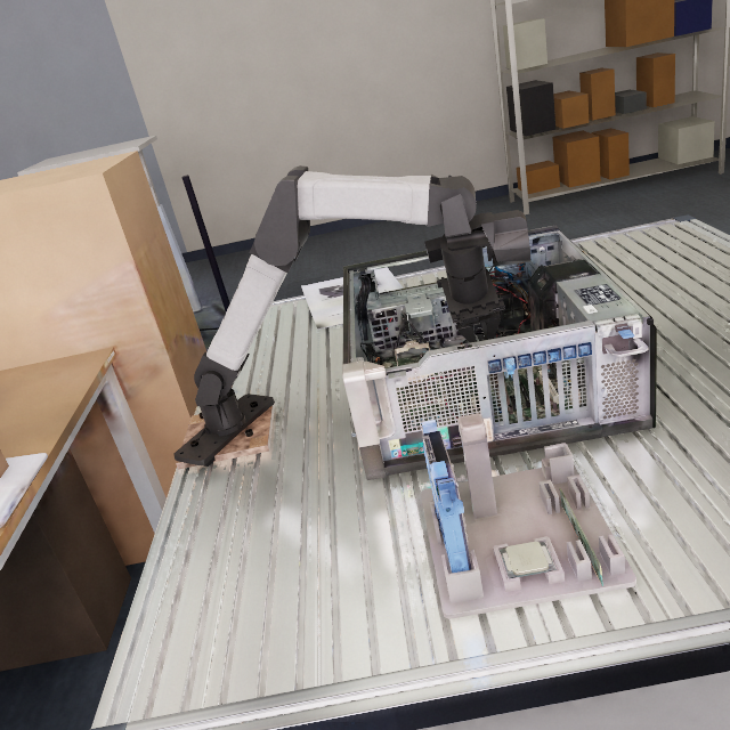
**What distance is the green ram stick near (580, 533) from the camera at? Use a full sentence.**
The camera sees the green ram stick near (580, 533) at a depth of 75.8 cm.

**What distance is the blue computer component near (455, 533) from the camera at? Use a full sentence.**
The camera sees the blue computer component near (455, 533) at a depth of 69.8 cm.

**What distance is the silver cpu chip near (514, 565) from the camera at? Use a full sentence.**
The camera sees the silver cpu chip near (514, 565) at a depth of 73.9 cm.

